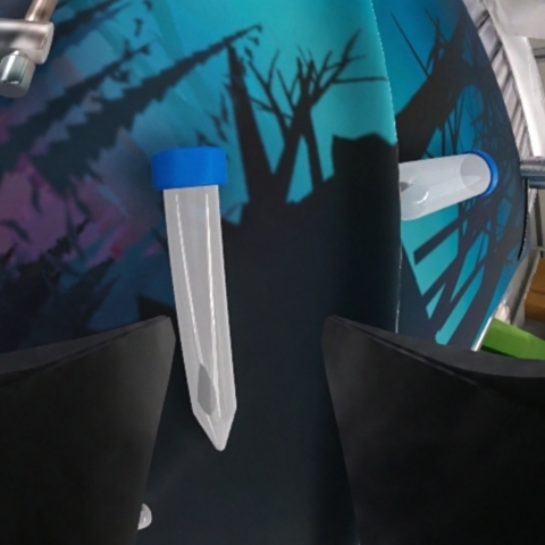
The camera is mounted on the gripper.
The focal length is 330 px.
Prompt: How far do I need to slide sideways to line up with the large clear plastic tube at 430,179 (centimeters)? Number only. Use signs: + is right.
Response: 8.4

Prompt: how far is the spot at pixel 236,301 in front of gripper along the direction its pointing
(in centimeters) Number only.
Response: 2.2

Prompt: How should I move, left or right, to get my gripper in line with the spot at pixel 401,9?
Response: right

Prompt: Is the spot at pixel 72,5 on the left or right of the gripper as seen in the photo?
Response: left

